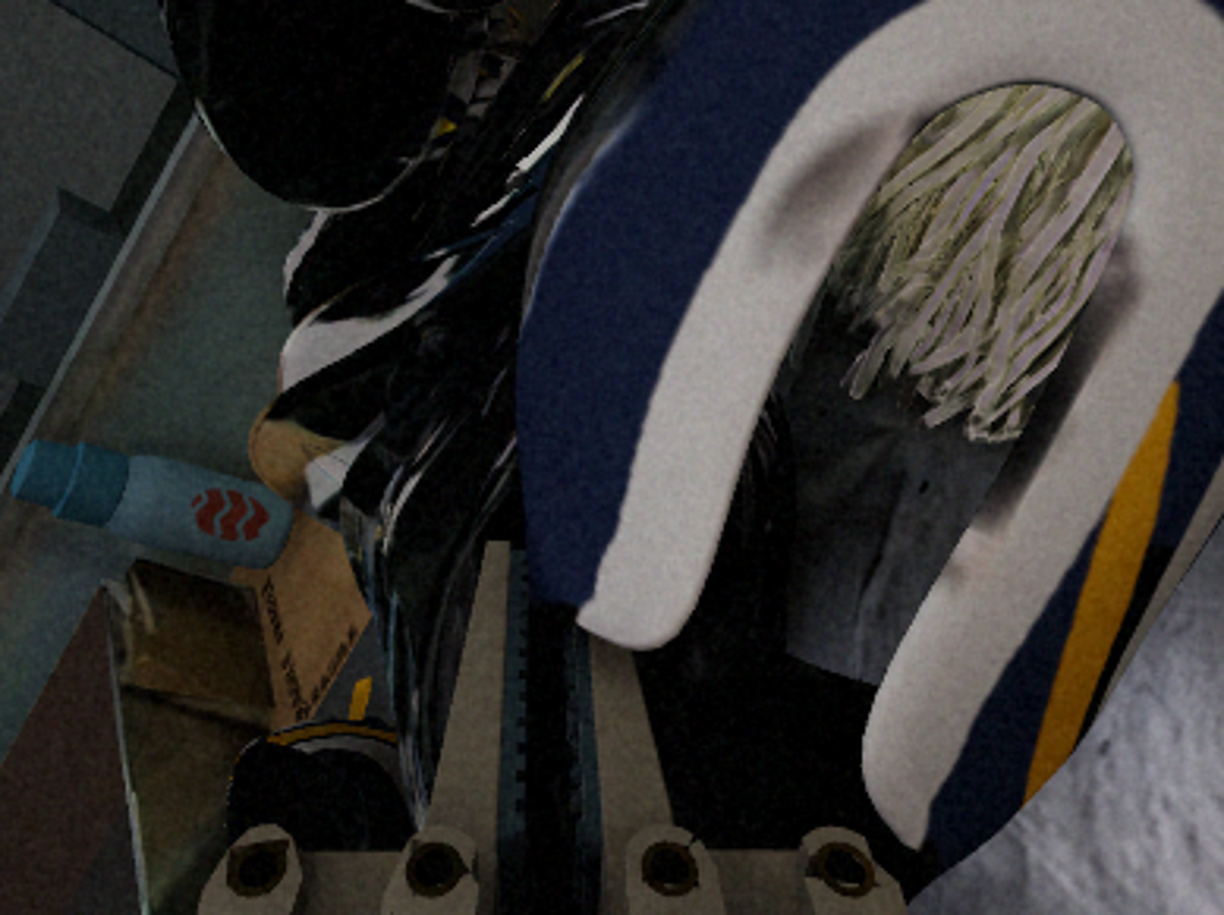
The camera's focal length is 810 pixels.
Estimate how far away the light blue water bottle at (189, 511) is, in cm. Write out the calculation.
Physical size ≈ 13.1 cm
Endpoints: (123, 492), (288, 539)
Size in the image = √((288 − 123)² + (539 − 492)²) = 172 px
Distance from the camera = focal length × physical size ÷ size in the image = 810 × 13.1 ÷ 172 = 61.7 cm
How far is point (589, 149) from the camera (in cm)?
14.8
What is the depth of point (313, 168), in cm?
46.4
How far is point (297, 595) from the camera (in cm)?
63.0
